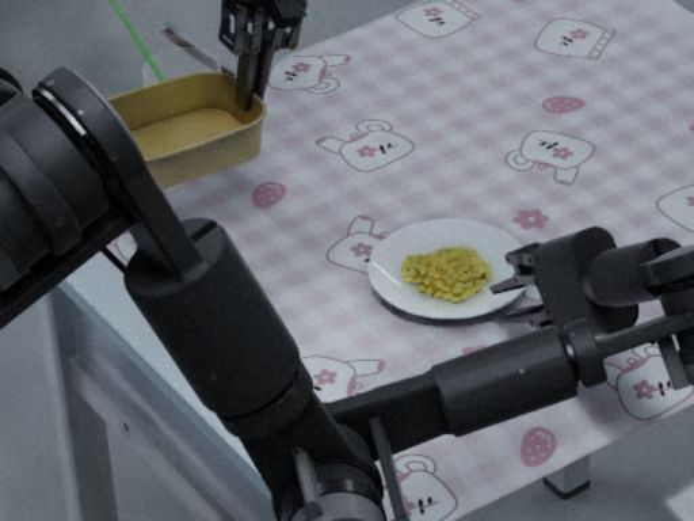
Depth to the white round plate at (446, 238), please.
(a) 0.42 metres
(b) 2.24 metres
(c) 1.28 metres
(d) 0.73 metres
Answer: b
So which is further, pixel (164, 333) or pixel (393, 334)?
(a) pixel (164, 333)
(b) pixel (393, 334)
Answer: b
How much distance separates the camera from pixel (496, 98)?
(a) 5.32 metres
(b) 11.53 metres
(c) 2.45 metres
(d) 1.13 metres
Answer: c
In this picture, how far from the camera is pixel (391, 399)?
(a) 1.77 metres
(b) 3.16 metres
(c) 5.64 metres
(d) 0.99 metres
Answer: a
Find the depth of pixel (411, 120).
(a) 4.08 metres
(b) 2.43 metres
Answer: b
